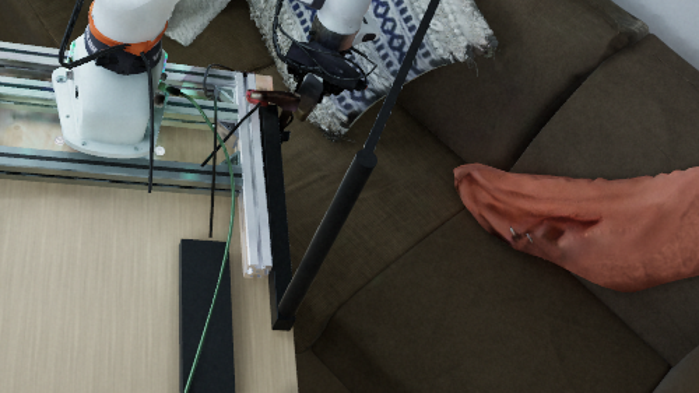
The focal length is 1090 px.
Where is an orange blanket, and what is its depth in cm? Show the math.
Position in the image: (566, 217)
Opposite edges: (620, 179), (620, 290)
Apparent size = 290 - 179 = 111 px
Actual size ~ 23.3 cm
Depth = focal length * actual size / apparent size = 1090 * 23.3 / 111 = 228.8 cm
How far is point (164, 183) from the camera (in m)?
1.763
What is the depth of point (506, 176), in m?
2.351
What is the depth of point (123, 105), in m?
1.698
